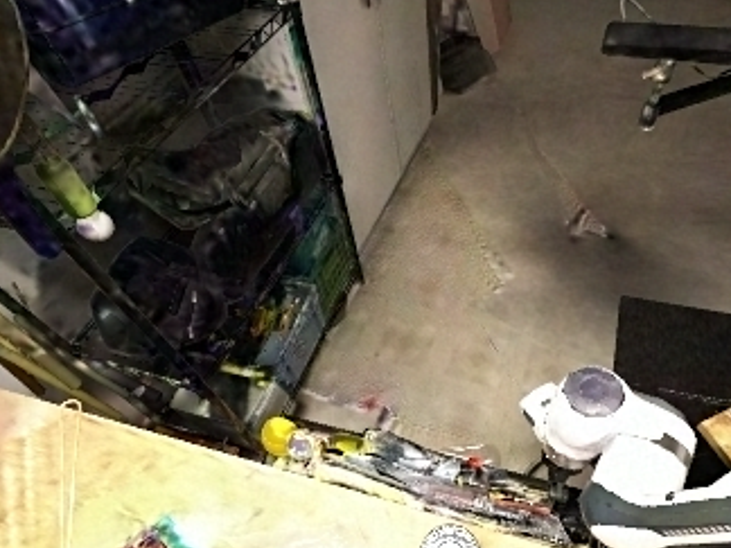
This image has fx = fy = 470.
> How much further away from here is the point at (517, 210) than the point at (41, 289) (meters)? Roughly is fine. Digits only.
0.9
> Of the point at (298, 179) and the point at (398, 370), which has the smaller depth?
point at (298, 179)
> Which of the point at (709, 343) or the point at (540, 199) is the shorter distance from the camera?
point at (709, 343)
